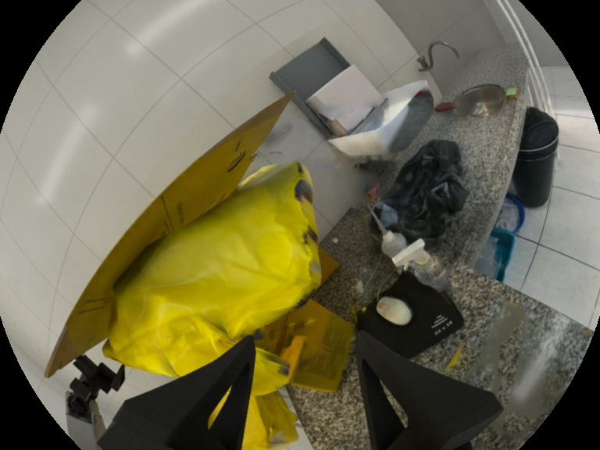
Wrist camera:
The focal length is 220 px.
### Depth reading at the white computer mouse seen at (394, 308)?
approx. 0.388 metres

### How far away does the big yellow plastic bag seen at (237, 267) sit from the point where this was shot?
approx. 0.204 metres

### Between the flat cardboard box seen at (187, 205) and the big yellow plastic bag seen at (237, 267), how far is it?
approx. 0.132 metres

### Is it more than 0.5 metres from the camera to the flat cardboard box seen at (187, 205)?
no

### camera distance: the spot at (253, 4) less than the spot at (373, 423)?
no

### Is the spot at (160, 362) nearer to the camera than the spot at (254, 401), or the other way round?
the spot at (160, 362)

